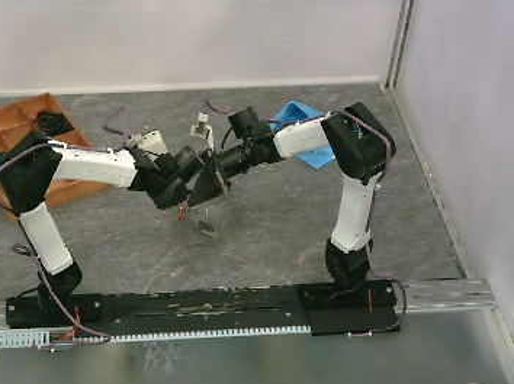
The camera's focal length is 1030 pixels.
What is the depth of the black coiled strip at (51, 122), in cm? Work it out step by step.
True span ≈ 7.5 cm
Endpoints: (37, 127), (65, 118)
Span in pixels = √((65 - 37)² + (127 - 118)²) = 29 px
Depth = focal length × true span / span in pixels = 1030 × 7.5 / 29 = 266.4 cm
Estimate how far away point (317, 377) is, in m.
2.016
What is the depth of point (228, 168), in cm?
216.9
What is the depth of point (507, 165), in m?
2.085
